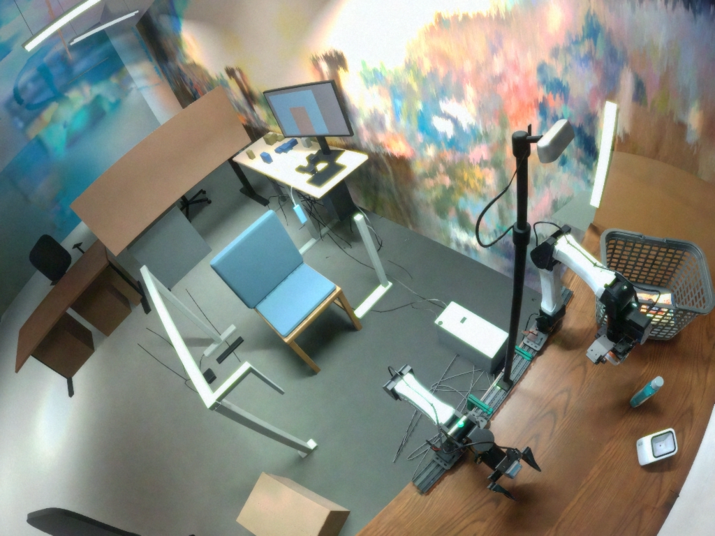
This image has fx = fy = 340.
The z-distance from the camera to the black cable at (491, 203) is 38.2 centimetres.
Comparing how far the grey plastic basket at (675, 244) and the white barcode scanner at (657, 451) are from the camera, the nearer is the white barcode scanner.
Between the grey plastic basket at (675, 244) and the black cable at (491, 203), the distance is 104.8 centimetres.
In the real scene, the spot at pixel (544, 146) and the spot at pixel (251, 303) are separated by 179.9 centimetres, point to point.
Seen from the camera, of the spot at pixel (274, 518) and the spot at pixel (268, 287) the further one is the spot at pixel (268, 287).
